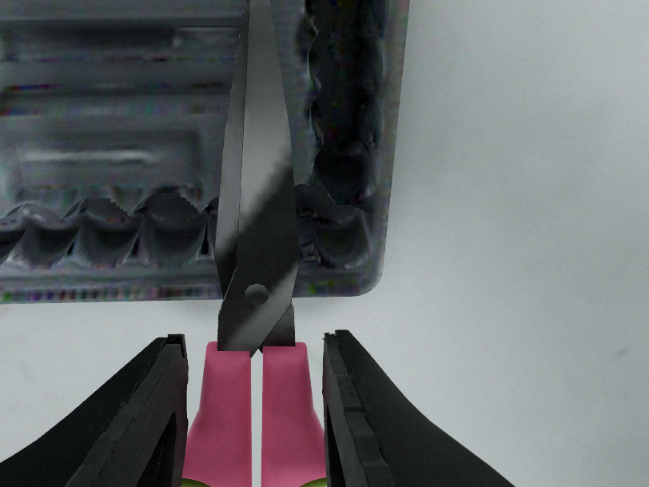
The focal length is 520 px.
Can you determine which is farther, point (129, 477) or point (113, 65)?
point (113, 65)

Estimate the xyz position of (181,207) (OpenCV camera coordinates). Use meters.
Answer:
(-0.042, -0.011, 0.153)

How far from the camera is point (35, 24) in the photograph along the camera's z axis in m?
0.119

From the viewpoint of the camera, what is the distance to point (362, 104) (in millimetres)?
146

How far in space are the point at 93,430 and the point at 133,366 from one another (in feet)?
0.067

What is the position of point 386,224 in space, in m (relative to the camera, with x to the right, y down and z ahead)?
(0.017, -0.005, 0.142)

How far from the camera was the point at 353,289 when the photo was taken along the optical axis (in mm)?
150

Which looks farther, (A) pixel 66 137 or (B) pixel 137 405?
(A) pixel 66 137

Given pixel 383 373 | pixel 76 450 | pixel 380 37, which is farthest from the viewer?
pixel 380 37

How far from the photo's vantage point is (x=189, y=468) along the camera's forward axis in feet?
0.329

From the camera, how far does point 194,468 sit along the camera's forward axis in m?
0.100

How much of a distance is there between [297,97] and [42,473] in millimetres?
98

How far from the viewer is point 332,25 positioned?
0.137 metres

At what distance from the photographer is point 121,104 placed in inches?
5.04

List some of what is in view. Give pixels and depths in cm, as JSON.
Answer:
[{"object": "scissors", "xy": [255, 258], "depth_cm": 8.7}]

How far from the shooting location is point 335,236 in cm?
16.2

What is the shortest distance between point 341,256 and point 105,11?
3.42 inches

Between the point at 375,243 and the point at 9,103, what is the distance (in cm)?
10.1
